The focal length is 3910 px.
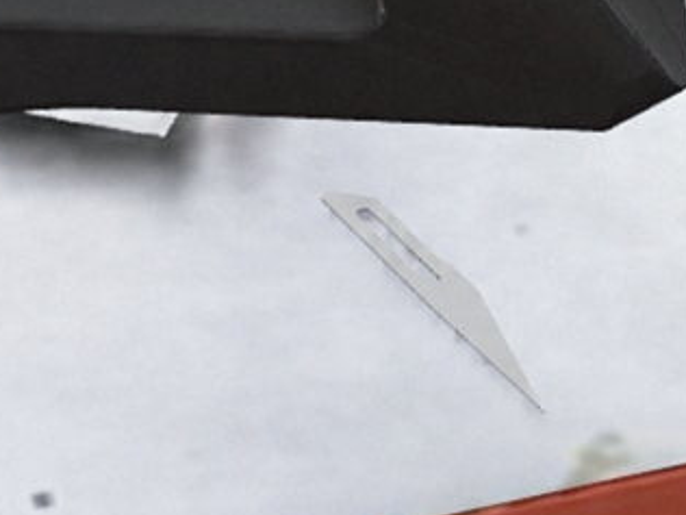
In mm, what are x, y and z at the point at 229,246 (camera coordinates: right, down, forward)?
(-12, -1, 429)

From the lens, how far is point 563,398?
0.410 metres

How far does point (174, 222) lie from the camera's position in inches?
17.00

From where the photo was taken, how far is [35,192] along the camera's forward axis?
436mm

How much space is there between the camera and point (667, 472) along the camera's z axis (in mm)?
398

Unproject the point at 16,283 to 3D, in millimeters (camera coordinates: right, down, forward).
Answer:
(-35, 3, 425)

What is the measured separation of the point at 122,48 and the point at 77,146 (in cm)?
17.0

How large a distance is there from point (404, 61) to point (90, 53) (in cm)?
2.4

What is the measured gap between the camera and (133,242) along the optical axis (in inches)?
16.90

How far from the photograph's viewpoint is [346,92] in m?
0.268

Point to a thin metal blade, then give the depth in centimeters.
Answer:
(465,309), 41.8 centimeters

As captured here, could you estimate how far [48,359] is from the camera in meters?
0.415

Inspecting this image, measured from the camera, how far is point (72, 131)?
1.456 ft

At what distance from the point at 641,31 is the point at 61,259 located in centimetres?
17.7
